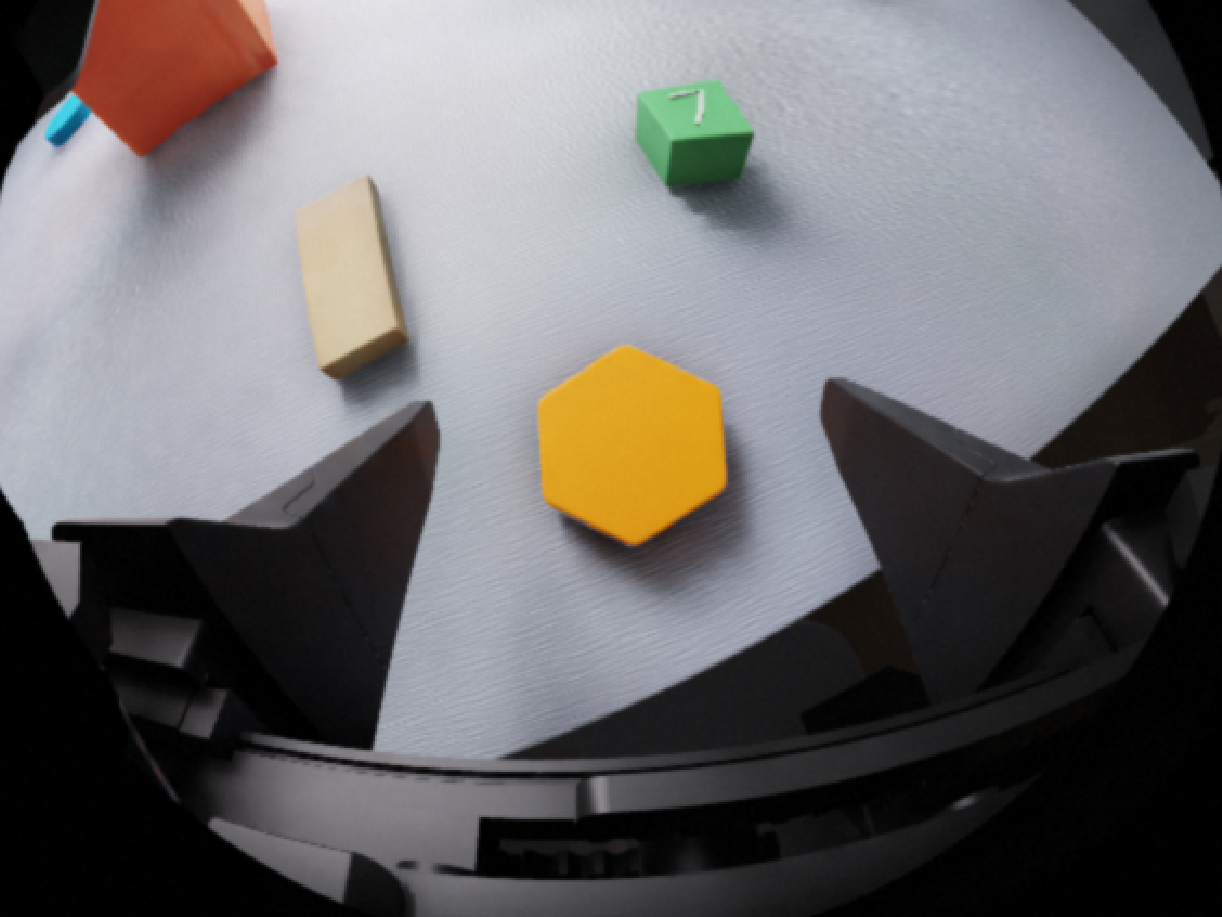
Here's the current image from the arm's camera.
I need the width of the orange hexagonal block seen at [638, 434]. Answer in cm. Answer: 5.2 cm.
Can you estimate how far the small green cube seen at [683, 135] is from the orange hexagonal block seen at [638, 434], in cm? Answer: 9.3 cm.
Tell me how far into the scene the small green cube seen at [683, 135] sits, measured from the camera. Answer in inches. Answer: 5.5 in.
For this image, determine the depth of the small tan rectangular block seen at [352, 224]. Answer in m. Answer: 0.154 m.
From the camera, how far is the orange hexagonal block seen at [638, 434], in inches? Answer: 5.2 in.
